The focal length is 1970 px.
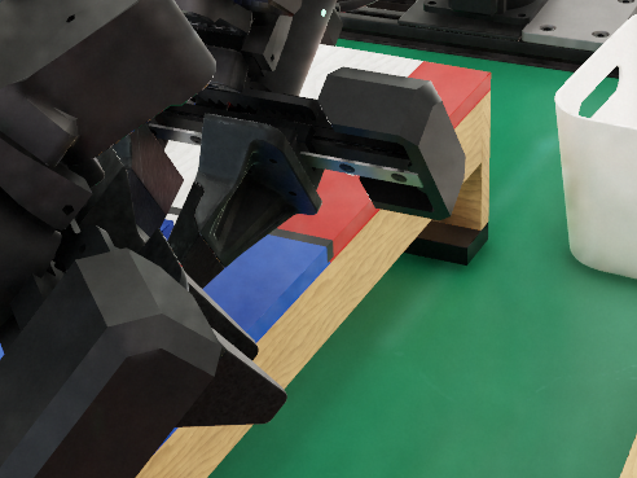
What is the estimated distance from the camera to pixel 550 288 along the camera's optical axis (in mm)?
916

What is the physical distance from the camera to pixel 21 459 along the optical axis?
0.454 meters

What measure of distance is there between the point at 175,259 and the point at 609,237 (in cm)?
44.2

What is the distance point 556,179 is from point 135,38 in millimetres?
550

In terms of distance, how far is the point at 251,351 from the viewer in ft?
1.920

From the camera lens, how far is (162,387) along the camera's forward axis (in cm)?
45.3

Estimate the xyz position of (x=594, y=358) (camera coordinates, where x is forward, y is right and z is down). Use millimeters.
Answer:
(863, 122, 52)

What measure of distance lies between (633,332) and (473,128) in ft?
0.389

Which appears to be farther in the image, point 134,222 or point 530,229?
point 530,229

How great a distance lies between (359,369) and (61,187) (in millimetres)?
382

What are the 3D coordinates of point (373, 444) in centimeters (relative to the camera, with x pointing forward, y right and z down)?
(81.1, 2.3, 8.5)

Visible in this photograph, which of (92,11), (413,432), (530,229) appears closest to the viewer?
(92,11)

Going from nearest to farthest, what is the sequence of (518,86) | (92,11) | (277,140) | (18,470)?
(18,470), (92,11), (277,140), (518,86)

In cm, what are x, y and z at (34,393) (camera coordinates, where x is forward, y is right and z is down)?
(46.0, -6.6, 3.6)

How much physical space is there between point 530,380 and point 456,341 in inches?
1.75

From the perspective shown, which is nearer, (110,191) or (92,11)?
(92,11)

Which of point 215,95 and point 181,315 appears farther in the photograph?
point 215,95

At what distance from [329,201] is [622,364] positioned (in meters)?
0.155

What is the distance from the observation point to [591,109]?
3.550ft

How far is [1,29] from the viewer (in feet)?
1.676

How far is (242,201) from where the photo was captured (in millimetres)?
710

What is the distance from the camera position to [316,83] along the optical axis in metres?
0.906

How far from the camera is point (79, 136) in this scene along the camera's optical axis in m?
0.495
